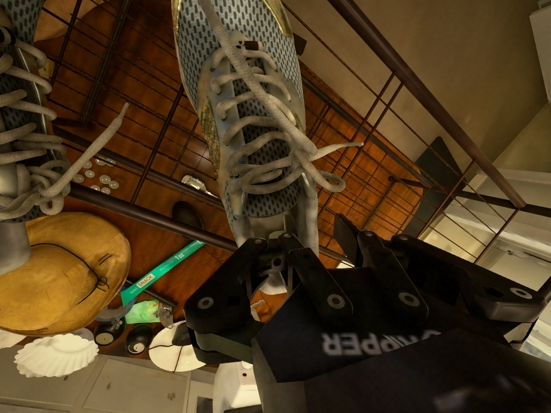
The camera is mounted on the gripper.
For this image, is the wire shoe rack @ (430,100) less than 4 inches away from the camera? no
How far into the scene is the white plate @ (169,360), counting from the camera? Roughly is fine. 25 inches
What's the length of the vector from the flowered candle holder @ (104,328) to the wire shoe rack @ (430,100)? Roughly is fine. 33 inches
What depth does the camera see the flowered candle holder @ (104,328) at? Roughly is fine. 20 inches
